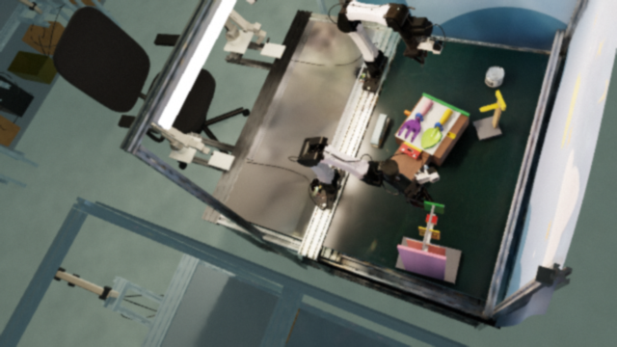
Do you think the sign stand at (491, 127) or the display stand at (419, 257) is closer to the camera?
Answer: The display stand.
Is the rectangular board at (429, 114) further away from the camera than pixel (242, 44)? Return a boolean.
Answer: False
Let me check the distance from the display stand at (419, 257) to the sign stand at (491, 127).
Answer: About 77 cm.
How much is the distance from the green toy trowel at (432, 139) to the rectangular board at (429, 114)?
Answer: About 12 cm.
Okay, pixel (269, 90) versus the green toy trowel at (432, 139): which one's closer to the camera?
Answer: The green toy trowel at (432, 139).
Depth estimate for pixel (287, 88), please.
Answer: About 225 cm.
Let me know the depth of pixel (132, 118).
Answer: About 254 cm.
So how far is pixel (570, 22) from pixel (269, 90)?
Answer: About 137 cm.
